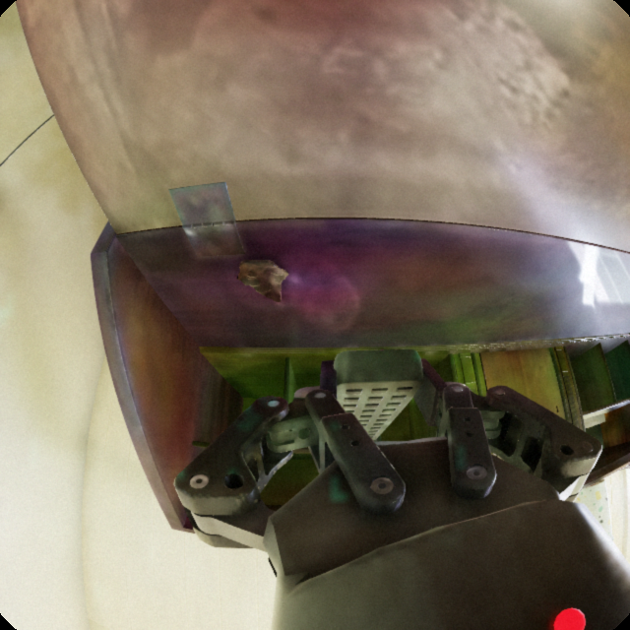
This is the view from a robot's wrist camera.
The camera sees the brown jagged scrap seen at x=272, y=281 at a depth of 0.255 m.
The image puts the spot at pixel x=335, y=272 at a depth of 0.253 m.
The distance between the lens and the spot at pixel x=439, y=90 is 0.117 m.
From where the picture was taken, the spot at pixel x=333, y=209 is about 0.193 m away.
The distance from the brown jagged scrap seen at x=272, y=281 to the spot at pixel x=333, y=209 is 0.090 m.
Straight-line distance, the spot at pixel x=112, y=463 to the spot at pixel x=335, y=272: 0.734 m.
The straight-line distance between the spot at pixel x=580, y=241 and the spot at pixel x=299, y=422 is 0.292 m.
